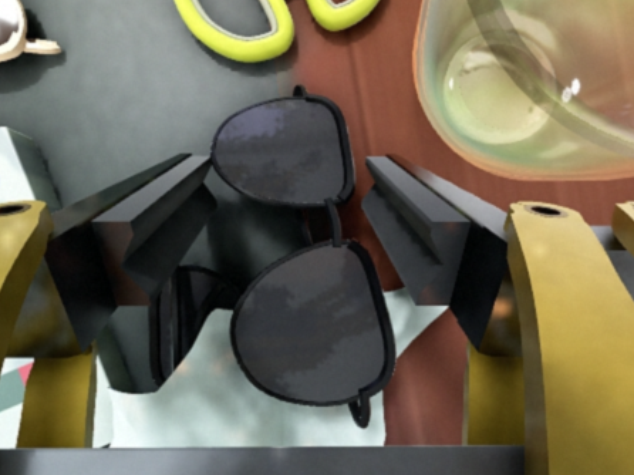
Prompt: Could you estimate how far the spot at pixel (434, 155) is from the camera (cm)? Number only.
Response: 15.0

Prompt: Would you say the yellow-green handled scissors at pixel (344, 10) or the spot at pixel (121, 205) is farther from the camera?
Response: yellow-green handled scissors at pixel (344, 10)

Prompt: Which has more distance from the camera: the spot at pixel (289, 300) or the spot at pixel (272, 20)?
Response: spot at pixel (272, 20)

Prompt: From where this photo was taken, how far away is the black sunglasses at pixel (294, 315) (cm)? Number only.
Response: 10.5

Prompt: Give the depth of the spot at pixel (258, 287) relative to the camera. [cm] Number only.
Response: 10.5

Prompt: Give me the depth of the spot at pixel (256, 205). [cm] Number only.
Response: 14.3

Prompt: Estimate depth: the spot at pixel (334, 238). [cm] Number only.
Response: 11.1

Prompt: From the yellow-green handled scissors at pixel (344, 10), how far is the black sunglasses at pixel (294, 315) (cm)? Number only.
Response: 12.8

